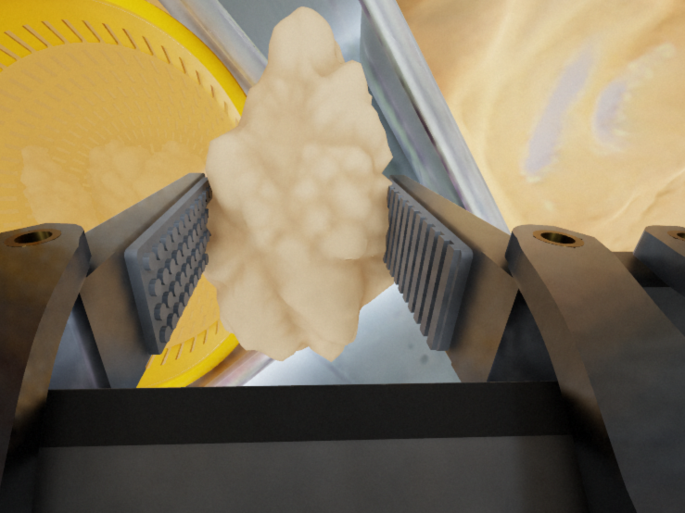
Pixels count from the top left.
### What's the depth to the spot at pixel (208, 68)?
Roughly 157 mm from the viewpoint.

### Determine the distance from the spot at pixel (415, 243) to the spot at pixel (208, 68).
Just about 146 mm.

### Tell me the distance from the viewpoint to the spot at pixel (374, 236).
About 95 mm.

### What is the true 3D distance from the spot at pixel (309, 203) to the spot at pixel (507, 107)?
It comes to 278 mm.

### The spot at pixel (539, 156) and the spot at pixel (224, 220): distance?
Estimated: 306 mm.

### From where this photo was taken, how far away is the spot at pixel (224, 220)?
Roughly 88 mm from the viewpoint.

